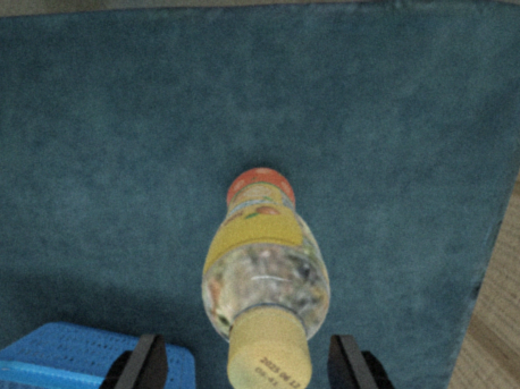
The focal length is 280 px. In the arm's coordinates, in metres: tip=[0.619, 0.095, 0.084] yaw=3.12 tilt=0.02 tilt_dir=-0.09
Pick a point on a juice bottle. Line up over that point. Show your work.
Juice bottle: at (278, 248)
Spot straight below the gripper: (248, 338)
Error right in the picture ≈ 0.012 m
Error up in the picture ≈ 0.028 m
Picture right, in the arm's axes = (cos(yaw), sin(yaw)) = (cos(3.12), sin(3.12)) = (-1.000, 0.022)
Picture up, in the arm's axes = (-sin(yaw), cos(yaw)) = (-0.022, -1.000)
Move = error right * picture right + error up * picture up = 0.012 * (-1.000, 0.022) + 0.028 * (-0.022, -1.000) = (-0.013, -0.028) m
Goal = tip + move = (0.619, 0.095) + (-0.013, -0.028) = (0.606, 0.067) m
Distance to move = sqrt((-0.013)^2 + (-0.028)^2) = 0.031 m
Lined up before the move (within 0.02 m)? 0.031 >= 0.02, so no
